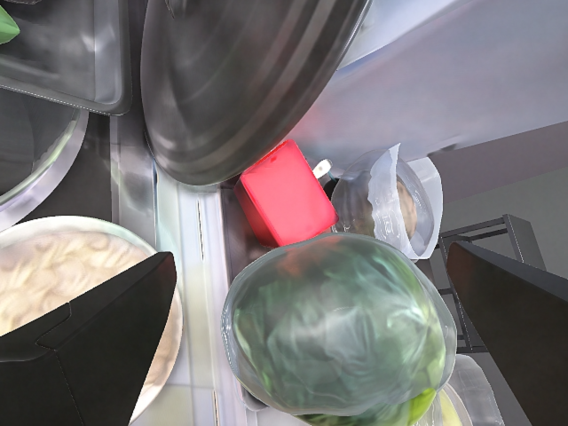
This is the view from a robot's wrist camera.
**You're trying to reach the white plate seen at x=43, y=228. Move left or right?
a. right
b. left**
b.

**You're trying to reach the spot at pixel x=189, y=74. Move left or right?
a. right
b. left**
b.

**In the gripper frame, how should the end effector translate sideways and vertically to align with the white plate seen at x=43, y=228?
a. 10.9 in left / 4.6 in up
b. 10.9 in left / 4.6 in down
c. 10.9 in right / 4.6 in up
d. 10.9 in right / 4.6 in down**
b.

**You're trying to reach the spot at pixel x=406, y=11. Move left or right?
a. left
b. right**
b.

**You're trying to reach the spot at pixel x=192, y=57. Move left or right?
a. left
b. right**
a.

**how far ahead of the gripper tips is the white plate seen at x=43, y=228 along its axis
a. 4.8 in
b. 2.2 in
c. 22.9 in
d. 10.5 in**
d.

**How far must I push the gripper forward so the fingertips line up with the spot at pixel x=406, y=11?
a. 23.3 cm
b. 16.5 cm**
a.

